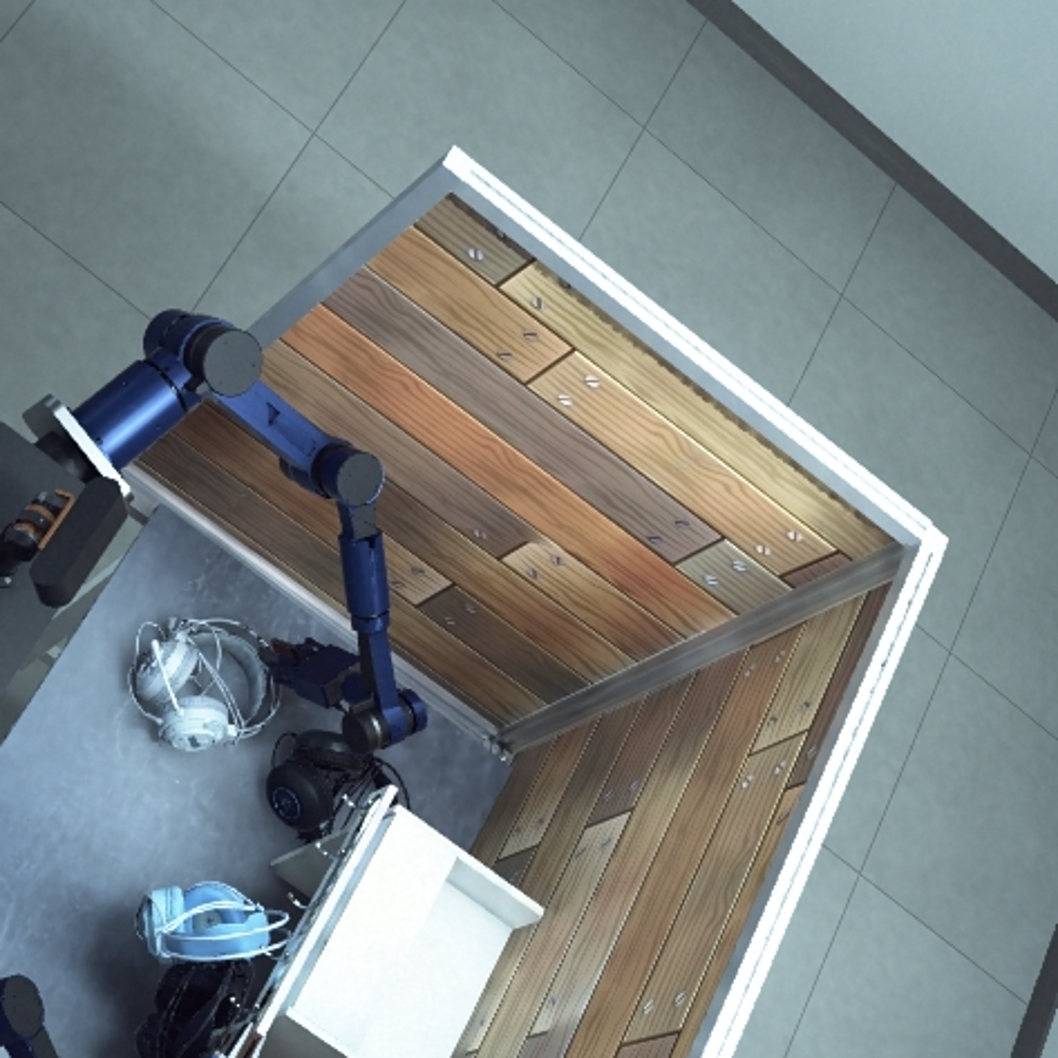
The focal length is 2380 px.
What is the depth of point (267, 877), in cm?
344.9
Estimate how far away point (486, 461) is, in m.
3.17
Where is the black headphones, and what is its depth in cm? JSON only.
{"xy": [296, 792], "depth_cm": 340.8}
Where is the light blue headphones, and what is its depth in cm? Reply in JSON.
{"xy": [227, 931], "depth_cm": 304.3}
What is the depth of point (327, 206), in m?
4.82
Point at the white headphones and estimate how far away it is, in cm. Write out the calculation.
Position in the image: (173, 656)
Opposite edges: (204, 620), (204, 749)
Apparent span = 749 - 620 = 129 px
Actual span ≈ 19.5 cm
Distance = focal length · actual span / apparent span = 2380 · 19.5 / 129 = 359.8 cm
